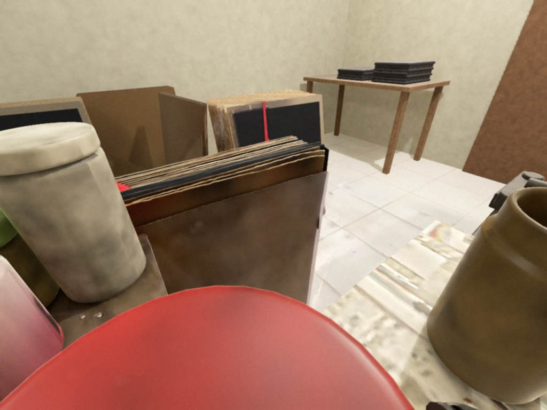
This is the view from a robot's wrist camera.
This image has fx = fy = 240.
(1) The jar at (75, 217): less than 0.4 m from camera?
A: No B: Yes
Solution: B
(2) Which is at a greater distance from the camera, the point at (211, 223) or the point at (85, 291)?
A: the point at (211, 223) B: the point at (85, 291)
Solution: A
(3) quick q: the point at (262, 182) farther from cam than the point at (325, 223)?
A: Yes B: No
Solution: B
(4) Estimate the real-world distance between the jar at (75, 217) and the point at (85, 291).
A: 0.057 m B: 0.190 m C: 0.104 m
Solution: C
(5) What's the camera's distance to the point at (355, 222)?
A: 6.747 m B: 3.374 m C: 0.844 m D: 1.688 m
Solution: D
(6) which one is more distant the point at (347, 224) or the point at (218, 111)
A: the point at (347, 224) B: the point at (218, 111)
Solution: A
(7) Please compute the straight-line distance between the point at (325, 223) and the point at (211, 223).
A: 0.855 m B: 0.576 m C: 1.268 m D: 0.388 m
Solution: C
